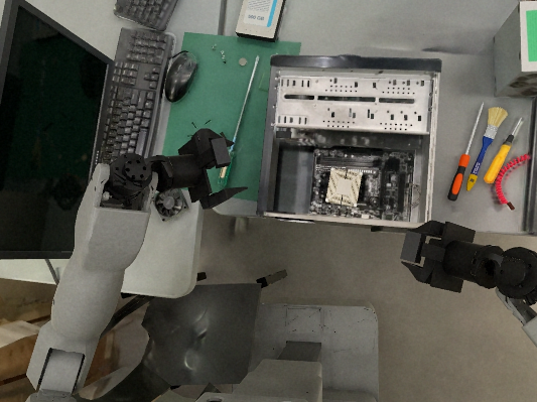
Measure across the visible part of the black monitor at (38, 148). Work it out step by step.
True span: about 47.5 cm
Edges: (18, 258), (62, 26)
Apparent span = sqrt((62 - 18)^2 + (258 - 26)^2) = 236 px
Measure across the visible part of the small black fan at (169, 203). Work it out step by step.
True span: about 8.0 cm
Edges: (156, 210), (184, 196)
Apparent span = sqrt((184 - 156)^2 + (210 - 196)^2) = 31 px
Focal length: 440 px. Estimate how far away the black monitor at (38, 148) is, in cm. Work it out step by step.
Distance = focal length * true span / apparent span = 440 * 47.5 / 236 = 88.6 cm
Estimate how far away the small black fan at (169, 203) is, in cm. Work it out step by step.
Distance = focal length * true span / apparent span = 440 * 8.0 / 31 = 113.5 cm
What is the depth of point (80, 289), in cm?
72.1
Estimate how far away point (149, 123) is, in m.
1.094
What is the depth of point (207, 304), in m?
1.336
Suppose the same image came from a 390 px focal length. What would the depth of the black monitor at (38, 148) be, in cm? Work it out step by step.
Distance = focal length * true span / apparent span = 390 * 47.5 / 236 = 78.5 cm
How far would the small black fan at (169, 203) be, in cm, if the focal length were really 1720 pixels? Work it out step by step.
Distance = focal length * true span / apparent span = 1720 * 8.0 / 31 = 443.9 cm
